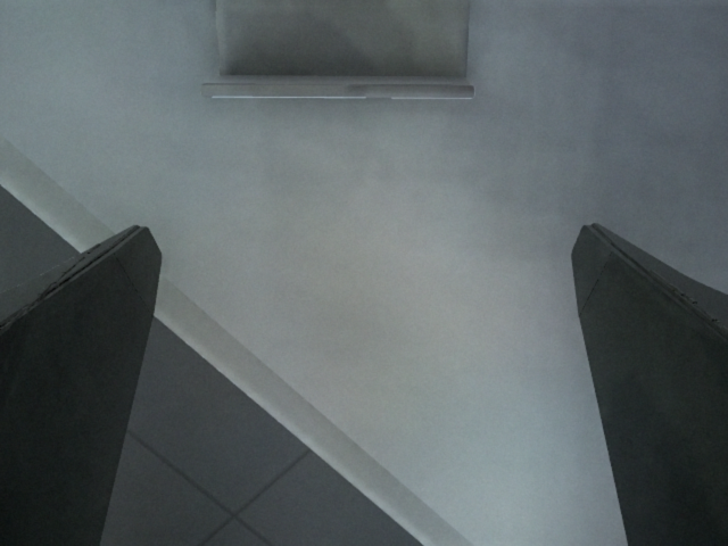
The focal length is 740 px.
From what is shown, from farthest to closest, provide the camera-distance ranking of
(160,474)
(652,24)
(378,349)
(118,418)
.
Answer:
(160,474) > (378,349) > (652,24) > (118,418)

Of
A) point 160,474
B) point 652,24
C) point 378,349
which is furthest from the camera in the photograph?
point 160,474

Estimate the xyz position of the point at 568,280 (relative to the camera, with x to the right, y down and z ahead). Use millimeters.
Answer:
(55, 2, 200)

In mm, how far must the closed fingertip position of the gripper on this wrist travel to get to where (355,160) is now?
48

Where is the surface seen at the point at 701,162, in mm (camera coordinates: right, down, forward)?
(85, -28, 188)

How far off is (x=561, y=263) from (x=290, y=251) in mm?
72

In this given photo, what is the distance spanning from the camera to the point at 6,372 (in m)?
0.10

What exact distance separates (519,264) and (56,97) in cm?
12.7

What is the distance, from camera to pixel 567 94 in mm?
183

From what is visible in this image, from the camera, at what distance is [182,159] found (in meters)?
0.19

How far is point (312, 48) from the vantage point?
17.9 centimetres

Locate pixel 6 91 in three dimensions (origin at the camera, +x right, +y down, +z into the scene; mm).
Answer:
(-90, -46, 187)

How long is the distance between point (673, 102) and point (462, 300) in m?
0.07

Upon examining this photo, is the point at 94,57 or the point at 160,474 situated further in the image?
the point at 160,474

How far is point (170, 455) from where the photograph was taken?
1746mm

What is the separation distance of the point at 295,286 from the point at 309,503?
1.67 metres

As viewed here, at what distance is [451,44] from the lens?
0.584 feet

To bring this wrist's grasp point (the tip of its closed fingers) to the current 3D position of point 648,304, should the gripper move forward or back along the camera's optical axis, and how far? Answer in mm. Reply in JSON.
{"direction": "back", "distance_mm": 33}

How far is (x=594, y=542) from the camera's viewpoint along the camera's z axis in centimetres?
22.9

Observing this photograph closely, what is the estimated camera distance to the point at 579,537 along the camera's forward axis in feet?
0.75

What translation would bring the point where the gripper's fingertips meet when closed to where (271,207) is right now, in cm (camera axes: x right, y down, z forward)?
(-2.4, -0.6, 5.0)

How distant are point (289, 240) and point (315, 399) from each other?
4.8 centimetres

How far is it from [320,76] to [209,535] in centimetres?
181.9

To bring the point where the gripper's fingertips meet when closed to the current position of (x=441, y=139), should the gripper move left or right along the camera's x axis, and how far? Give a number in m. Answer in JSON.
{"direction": "right", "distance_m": 0.020}

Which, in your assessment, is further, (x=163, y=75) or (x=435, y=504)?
(x=435, y=504)

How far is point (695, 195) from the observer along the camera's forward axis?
0.625 feet

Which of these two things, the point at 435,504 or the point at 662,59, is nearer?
the point at 662,59
